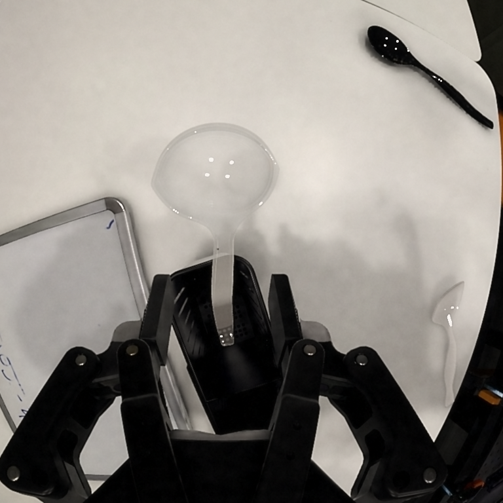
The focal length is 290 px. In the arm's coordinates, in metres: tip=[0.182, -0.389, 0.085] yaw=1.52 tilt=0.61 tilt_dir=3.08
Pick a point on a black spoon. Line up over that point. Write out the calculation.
Black spoon: at (388, 46)
Going straight down, the gripper lands at: (221, 272)
Gap right in the picture ≈ 0.227 m
Gap up in the picture ≈ 0.292 m
Picture right, in the arm's axes = (cos(yaw), sin(yaw)) = (cos(1.52), sin(1.52)) = (0.051, 0.999)
Picture up, in the arm's axes = (-sin(yaw), cos(yaw)) = (-0.999, 0.051)
Move = gap right × picture right + gap up × picture up = 0.227 × (0.051, 0.999) + 0.292 × (-0.999, 0.051) = (-0.280, 0.242) m
Goal = tip + move = (0.182, -0.389) + (-0.280, 0.242) = (-0.098, -0.147) m
Length of the move = √((-0.280)² + 0.242²) = 0.370 m
Lined up before moving (within 0.02 m)? 0.370 ≥ 0.02, so no
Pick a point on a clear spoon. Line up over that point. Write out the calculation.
Clear spoon: at (449, 306)
Going straight down, the gripper lands at: (221, 272)
Gap right in the picture ≈ 0.301 m
Gap up in the picture ≈ -0.063 m
Picture right, in the arm's axes = (cos(yaw), sin(yaw)) = (cos(1.52), sin(1.52)) = (0.051, 0.999)
Picture up, in the arm's axes = (-sin(yaw), cos(yaw)) = (-0.999, 0.051)
Move = gap right × picture right + gap up × picture up = 0.301 × (0.051, 0.999) + (-0.063) × (-0.999, 0.051) = (0.078, 0.297) m
Goal = tip + move = (0.182, -0.389) + (0.078, 0.297) = (0.260, -0.092) m
Length of the move = √(0.078² + 0.297²) = 0.307 m
Lined up before moving (within 0.02 m)? 0.307 ≥ 0.02, so no
